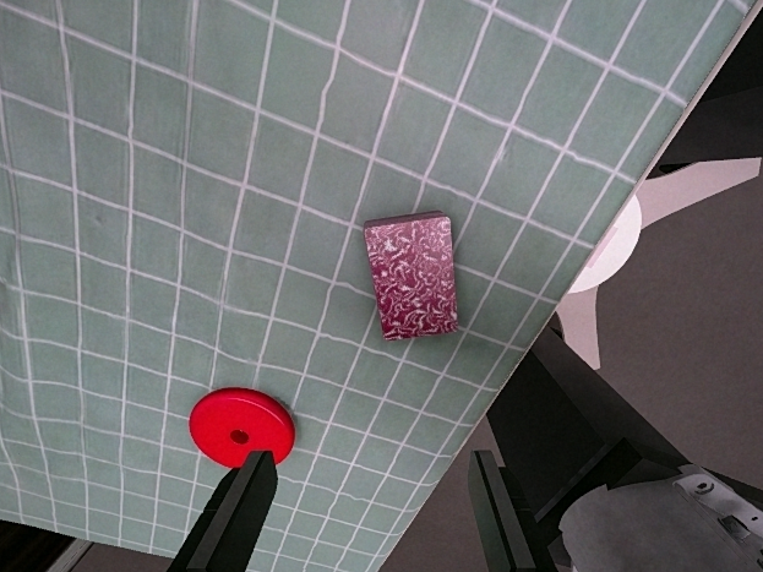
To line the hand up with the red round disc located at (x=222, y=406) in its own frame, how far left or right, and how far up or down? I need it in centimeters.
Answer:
left: 14.4 centimeters / down: 7.9 centimeters
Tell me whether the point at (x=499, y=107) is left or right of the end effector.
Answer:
right
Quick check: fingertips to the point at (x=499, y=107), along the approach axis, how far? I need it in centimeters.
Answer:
12.4 centimeters
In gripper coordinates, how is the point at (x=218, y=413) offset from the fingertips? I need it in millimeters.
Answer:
left: 149 millimeters / down: 88 millimeters / forward: 115 millimeters
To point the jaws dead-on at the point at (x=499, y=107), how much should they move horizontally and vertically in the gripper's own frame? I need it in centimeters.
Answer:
right: 7.5 centimeters / up: 15.0 centimeters
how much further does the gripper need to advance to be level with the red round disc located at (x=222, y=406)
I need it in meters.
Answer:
0.115 meters
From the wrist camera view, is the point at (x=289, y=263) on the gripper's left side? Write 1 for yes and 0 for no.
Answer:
1
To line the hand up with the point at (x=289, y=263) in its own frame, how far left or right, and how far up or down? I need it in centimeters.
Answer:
left: 7.2 centimeters / up: 4.8 centimeters
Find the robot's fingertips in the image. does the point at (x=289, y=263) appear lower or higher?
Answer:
higher
